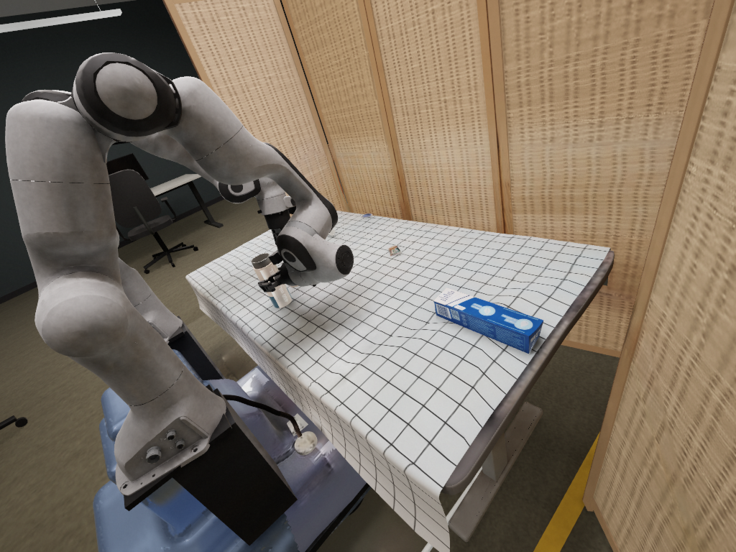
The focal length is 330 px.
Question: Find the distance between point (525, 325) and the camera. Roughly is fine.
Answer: The camera is 64 cm from point (525, 325).

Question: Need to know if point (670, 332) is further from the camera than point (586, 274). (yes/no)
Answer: no

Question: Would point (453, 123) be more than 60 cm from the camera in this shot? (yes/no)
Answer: yes

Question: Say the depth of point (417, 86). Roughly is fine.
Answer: About 124 cm from the camera.

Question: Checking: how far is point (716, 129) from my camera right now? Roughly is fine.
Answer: It's roughly 43 cm from the lens.

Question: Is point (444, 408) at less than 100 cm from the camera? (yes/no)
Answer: yes

